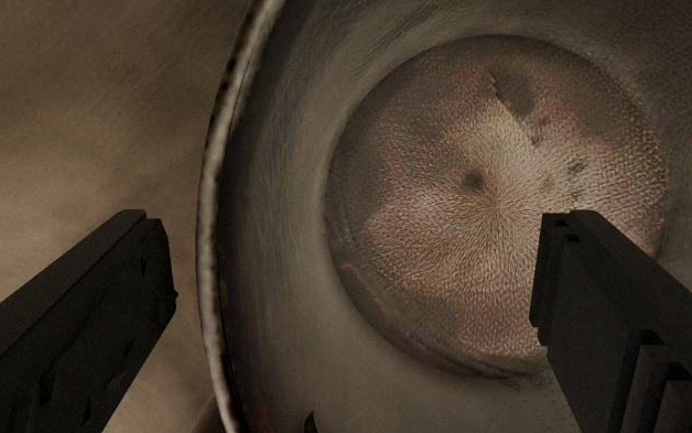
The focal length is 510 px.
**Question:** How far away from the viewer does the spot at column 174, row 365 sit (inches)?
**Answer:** 7.4 inches

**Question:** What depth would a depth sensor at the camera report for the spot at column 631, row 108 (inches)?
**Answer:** 7.2 inches

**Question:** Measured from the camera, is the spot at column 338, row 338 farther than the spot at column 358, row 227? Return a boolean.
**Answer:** False

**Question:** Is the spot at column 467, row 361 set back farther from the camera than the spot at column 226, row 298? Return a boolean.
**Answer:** True

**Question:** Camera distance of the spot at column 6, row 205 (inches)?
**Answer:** 6.2 inches

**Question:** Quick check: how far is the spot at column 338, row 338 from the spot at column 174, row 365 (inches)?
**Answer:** 3.1 inches

